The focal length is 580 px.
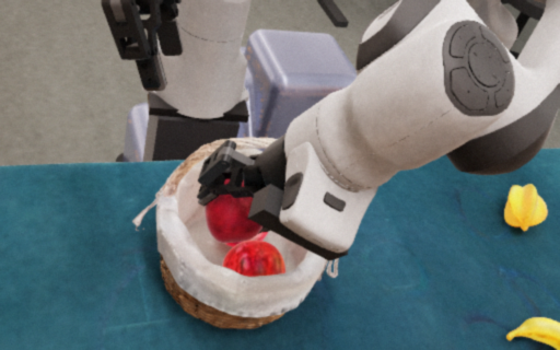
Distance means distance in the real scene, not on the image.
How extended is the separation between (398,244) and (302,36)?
54.9cm

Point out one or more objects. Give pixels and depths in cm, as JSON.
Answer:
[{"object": "yellow banana", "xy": [539, 327], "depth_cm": 79.0}, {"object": "yellow star fruit", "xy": [516, 210], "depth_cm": 95.3}]

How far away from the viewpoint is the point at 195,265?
0.616 metres

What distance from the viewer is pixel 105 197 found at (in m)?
0.801

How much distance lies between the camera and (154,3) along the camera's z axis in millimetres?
503

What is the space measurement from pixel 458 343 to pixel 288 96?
1.823 feet

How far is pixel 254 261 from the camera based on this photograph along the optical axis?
0.681 meters

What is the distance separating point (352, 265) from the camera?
825 millimetres

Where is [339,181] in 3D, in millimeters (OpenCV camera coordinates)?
(48, 5, 467)

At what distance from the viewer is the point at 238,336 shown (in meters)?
0.694

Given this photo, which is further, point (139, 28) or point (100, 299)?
point (100, 299)

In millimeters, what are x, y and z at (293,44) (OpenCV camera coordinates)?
(28, -271, 1196)

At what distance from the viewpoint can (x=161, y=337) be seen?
2.188 feet

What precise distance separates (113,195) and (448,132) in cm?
54.4

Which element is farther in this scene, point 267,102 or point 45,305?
point 267,102

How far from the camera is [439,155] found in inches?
16.67

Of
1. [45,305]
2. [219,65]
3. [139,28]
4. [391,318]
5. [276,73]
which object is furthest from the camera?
[276,73]

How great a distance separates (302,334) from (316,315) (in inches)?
1.44
